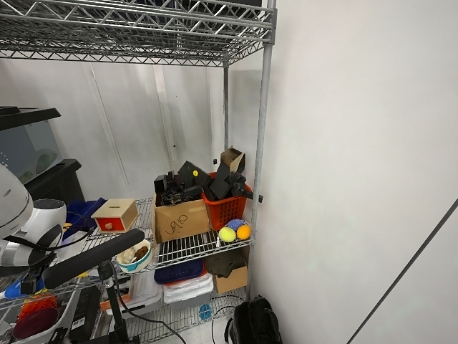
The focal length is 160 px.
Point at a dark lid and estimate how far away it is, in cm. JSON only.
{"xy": [31, 116], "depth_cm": 67.4}
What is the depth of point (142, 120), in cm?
137.0
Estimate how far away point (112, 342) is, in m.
0.444
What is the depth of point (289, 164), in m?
0.570
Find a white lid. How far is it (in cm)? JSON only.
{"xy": [179, 284], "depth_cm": 98.9}
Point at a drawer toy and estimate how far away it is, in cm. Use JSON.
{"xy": [111, 216], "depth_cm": 79.4}
